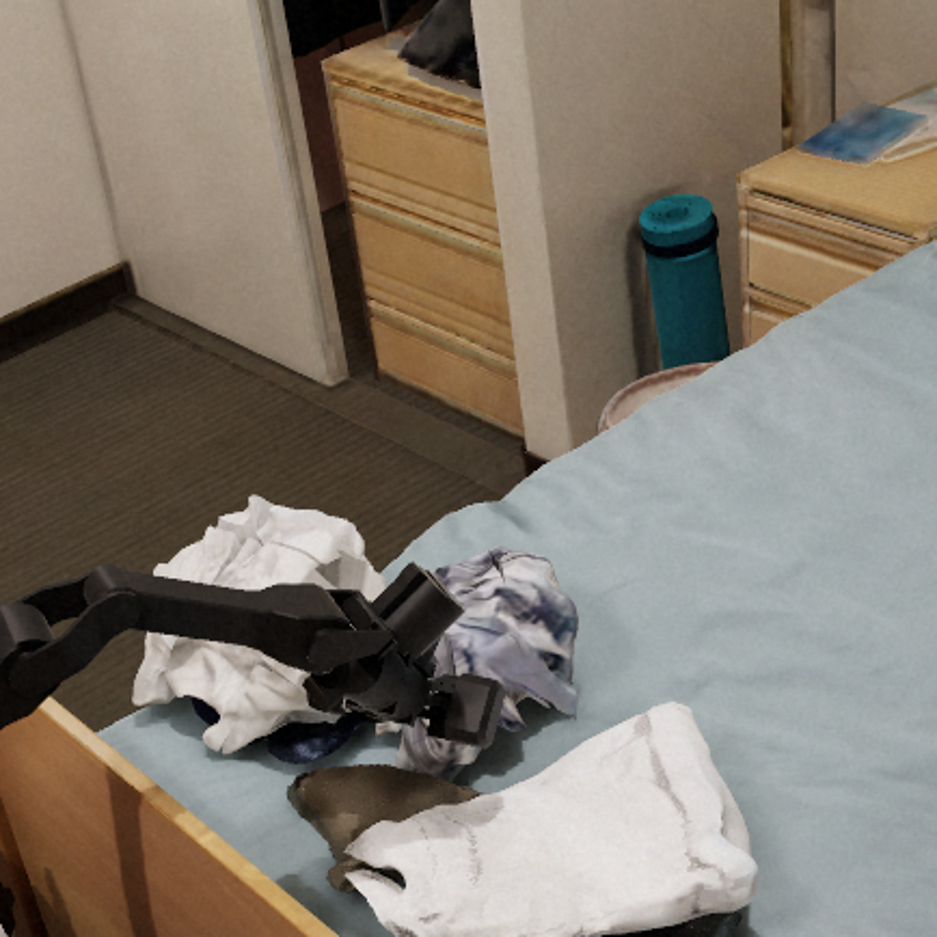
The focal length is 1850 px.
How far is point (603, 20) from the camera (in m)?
3.17
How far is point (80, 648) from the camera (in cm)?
146.6
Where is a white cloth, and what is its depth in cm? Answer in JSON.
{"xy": [579, 853], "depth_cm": 163.6}
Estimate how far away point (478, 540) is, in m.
2.15
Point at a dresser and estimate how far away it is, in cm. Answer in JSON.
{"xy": [467, 163], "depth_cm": 353.7}
